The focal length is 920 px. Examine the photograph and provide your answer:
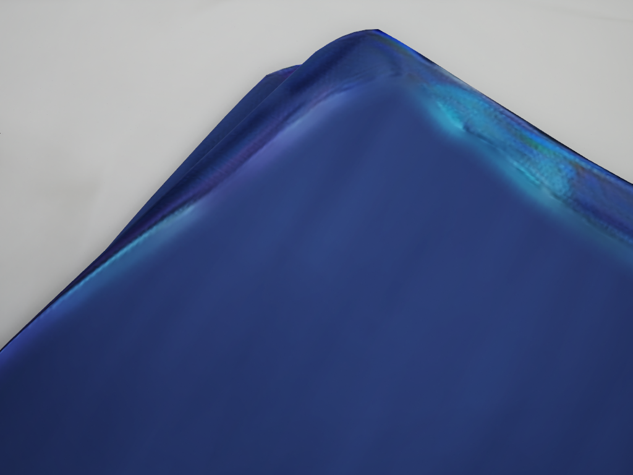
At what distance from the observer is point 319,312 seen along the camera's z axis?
349mm

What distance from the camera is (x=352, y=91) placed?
390mm

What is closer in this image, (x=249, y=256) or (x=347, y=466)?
(x=347, y=466)

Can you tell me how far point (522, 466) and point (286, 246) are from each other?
4.74 inches

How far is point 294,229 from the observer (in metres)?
0.365

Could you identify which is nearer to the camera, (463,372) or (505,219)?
(463,372)

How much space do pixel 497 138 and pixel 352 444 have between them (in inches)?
5.35

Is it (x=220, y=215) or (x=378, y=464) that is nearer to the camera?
(x=378, y=464)

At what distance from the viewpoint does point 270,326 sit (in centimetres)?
35.0

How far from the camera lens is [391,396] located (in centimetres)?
33.8

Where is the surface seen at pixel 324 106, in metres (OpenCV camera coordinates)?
(0.004, -0.055, 0.389)

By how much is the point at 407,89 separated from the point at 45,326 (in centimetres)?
17.5

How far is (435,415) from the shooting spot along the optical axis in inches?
13.15

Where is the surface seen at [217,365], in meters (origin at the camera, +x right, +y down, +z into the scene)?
(-0.037, 0.048, 0.346)

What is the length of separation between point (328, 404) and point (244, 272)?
6.2 cm

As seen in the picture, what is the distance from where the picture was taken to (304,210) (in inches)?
14.50

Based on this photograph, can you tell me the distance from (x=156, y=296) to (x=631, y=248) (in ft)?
0.608

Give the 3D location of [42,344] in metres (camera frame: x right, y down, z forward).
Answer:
(-0.104, 0.041, 0.350)

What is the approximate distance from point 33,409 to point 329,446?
11.1 cm

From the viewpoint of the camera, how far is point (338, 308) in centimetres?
34.9

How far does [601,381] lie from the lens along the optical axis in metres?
0.337
